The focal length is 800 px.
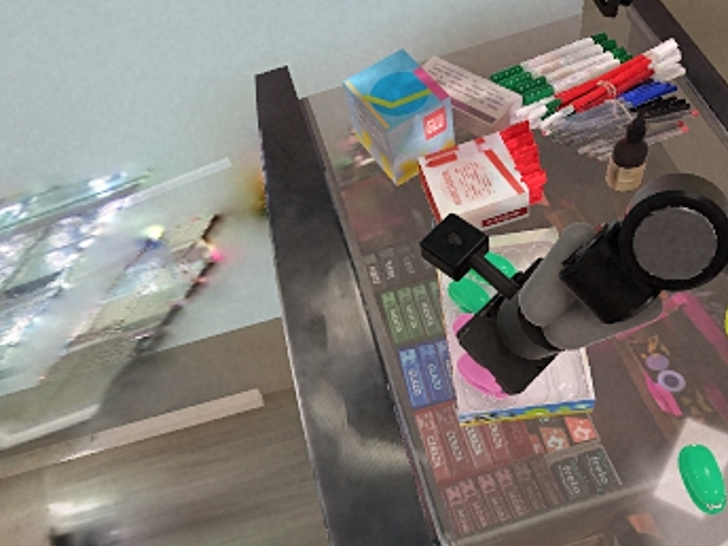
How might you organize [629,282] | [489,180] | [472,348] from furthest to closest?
[489,180], [472,348], [629,282]

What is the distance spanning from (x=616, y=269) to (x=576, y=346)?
0.075 metres

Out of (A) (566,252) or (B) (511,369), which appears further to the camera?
(B) (511,369)

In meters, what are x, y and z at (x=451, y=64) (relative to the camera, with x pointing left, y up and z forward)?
(-0.111, 0.259, 1.003)

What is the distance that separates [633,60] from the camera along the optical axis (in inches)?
37.67

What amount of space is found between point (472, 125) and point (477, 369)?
329mm

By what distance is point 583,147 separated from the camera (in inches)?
36.63

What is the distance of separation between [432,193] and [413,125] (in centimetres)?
7.9

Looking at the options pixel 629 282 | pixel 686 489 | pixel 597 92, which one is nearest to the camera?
pixel 629 282

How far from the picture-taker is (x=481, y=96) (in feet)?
3.169

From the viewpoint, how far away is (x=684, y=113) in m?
0.932

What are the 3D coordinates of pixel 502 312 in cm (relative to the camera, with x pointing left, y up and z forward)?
(-11.1, -3.1, 63.5)

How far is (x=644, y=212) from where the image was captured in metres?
0.493

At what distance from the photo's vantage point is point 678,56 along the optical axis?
954 millimetres

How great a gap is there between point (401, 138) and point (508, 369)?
0.349m

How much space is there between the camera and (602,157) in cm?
91.8

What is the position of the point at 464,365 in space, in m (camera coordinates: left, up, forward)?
(-0.100, -0.090, 0.782)

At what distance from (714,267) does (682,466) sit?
291 millimetres

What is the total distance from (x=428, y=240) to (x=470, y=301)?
0.188 meters

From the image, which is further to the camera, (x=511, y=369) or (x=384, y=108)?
(x=384, y=108)

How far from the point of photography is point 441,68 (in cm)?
100.2

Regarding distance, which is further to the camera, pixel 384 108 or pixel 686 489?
pixel 384 108

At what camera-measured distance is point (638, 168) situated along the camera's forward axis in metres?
0.858
